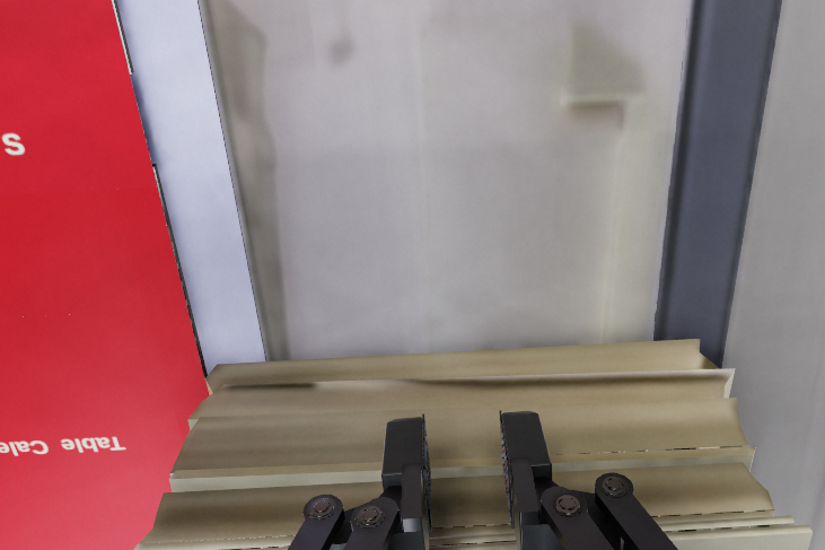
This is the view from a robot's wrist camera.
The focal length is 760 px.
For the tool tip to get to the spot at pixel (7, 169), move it 12.3 centimeters left, 4.3 centimeters up and 5.9 centimeters forward.
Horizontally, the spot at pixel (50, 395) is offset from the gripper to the left.
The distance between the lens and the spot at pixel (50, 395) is 24.8 centimeters.
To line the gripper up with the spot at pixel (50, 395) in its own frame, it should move 13.1 centimeters left and 3.9 centimeters down.
